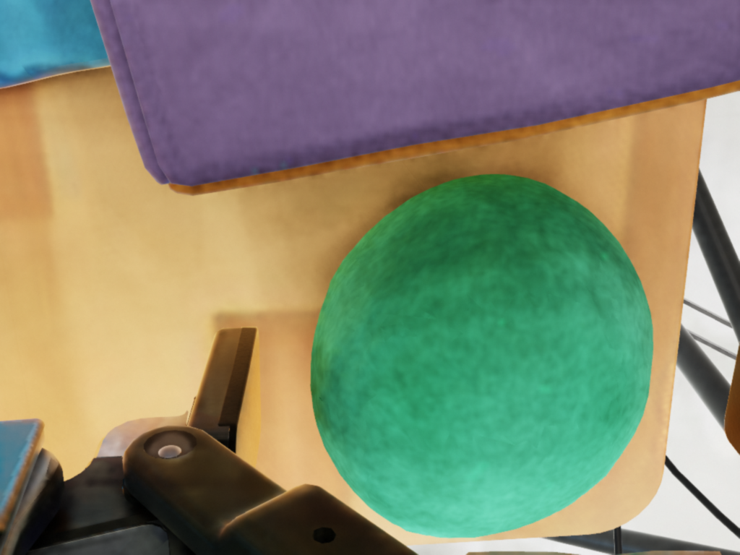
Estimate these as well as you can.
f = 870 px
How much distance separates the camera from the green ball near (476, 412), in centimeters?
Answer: roughly 13.3 cm
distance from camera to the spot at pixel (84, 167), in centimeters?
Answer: roughly 18.0 cm
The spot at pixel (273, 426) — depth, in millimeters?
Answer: roughly 204 mm
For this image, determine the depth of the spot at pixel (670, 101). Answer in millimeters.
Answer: roughly 104 mm
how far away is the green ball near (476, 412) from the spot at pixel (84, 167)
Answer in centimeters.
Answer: roughly 9.8 cm
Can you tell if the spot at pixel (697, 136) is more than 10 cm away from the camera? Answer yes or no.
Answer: yes
